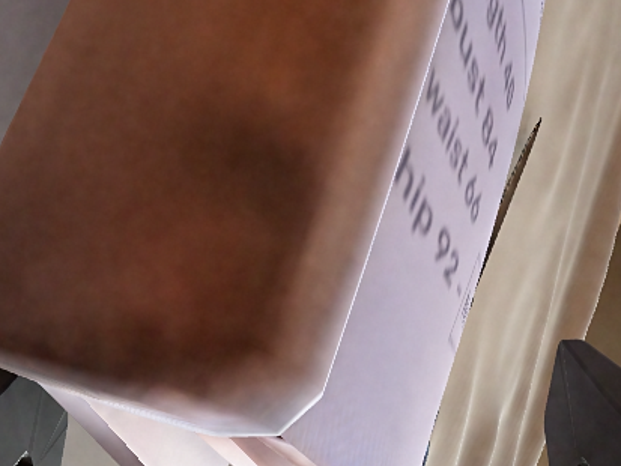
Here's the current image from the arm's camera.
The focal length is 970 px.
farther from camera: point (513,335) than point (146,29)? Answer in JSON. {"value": true}
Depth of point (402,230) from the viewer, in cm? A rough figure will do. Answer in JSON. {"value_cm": 12}
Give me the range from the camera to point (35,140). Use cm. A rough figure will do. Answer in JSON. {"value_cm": 8}
